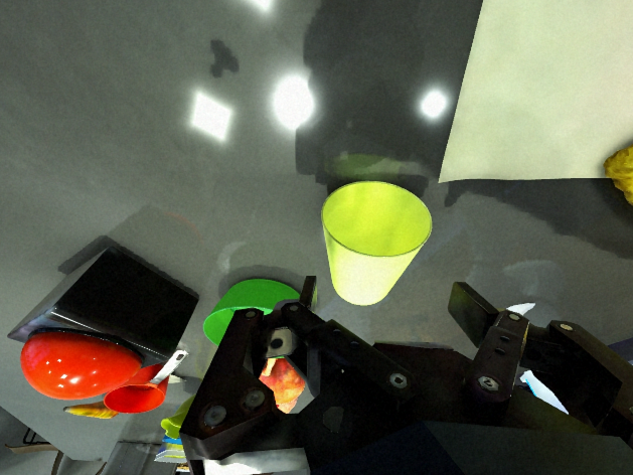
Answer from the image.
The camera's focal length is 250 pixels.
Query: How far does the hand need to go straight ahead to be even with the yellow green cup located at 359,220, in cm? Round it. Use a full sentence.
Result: The approach-axis offset between the TCP and the yellow green cup located at 359,220 is 7 cm.
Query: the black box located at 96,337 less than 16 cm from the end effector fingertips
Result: No.
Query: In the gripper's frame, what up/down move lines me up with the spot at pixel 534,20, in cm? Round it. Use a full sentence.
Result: The TCP, moving up or down in the gripper's frame to center on the spot at pixel 534,20, needs to go 15 cm up.
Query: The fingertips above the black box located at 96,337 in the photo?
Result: Yes.
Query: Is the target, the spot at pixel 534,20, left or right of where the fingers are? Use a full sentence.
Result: For alignment with the spot at pixel 534,20, the direction of travel is right.
